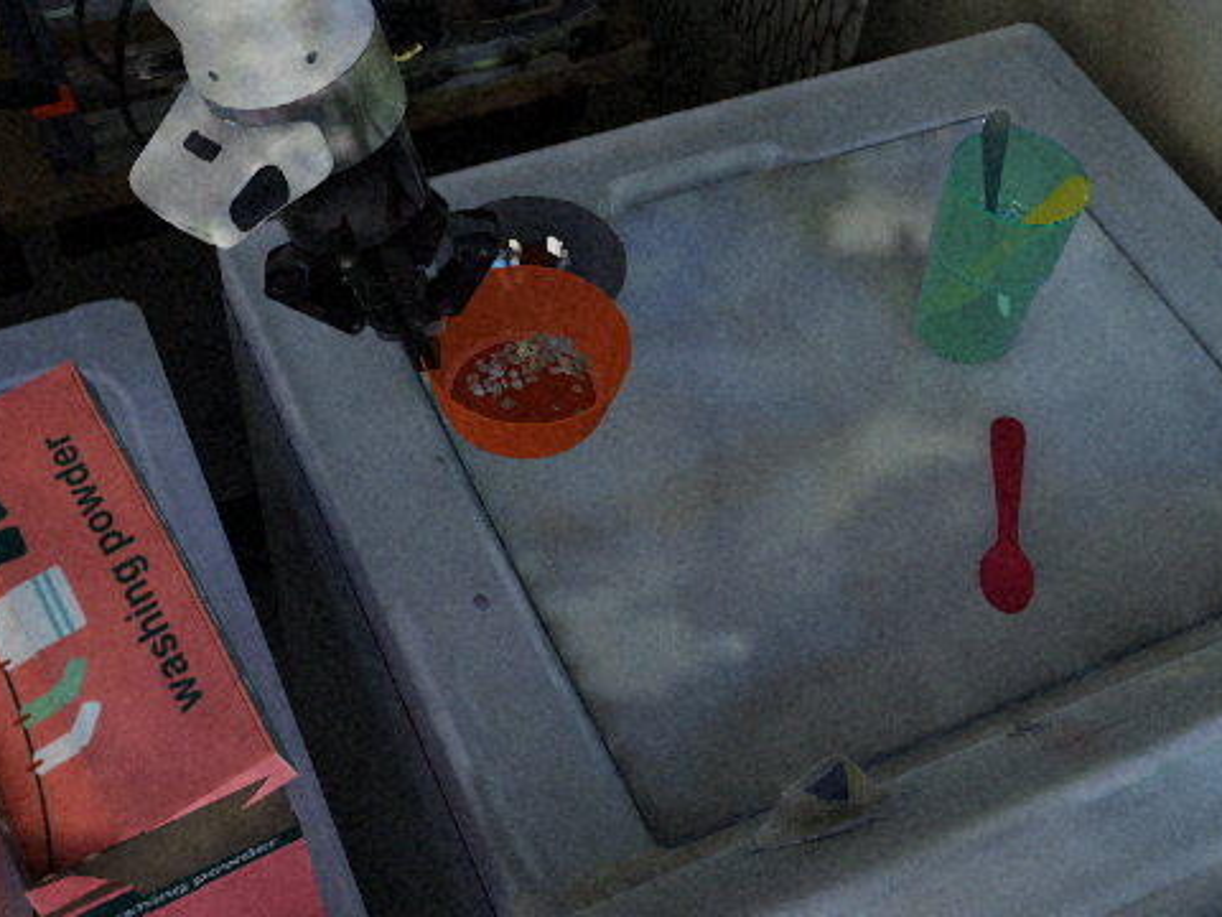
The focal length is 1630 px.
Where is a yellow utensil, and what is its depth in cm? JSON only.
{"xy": [1050, 207], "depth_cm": 98.8}
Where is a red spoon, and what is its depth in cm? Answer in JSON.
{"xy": [1004, 566], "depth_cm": 98.9}
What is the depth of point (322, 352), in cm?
105.9
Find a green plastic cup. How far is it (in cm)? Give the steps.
Pixel: (973, 329)
Edges: (965, 363), (1031, 133)
Apparent size = √((1031 - 965)² + (363 - 133)²) = 239 px
Physical size ≈ 15.5 cm
Distance = focal length · physical size / apparent size = 1630 · 15.5 / 239 = 105.7 cm
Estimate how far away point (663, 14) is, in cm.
184.4
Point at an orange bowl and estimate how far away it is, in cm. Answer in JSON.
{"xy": [604, 340], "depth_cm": 94.7}
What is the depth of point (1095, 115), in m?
1.263
